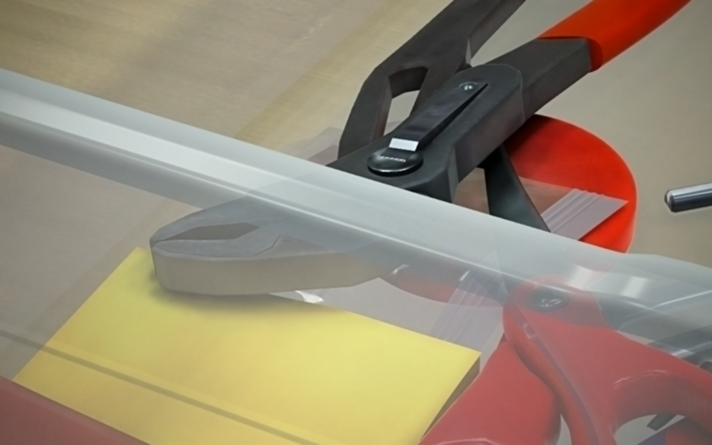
The 3D distance between the orange handled pliers at 469,104 and the steel pin at 681,203 comes to 5 cm.
Relative to the camera, the orange handled pliers at 469,104 sits at a depth of 58 cm.
Seen from the camera, the steel pin at 681,203 lies at a depth of 59 cm.
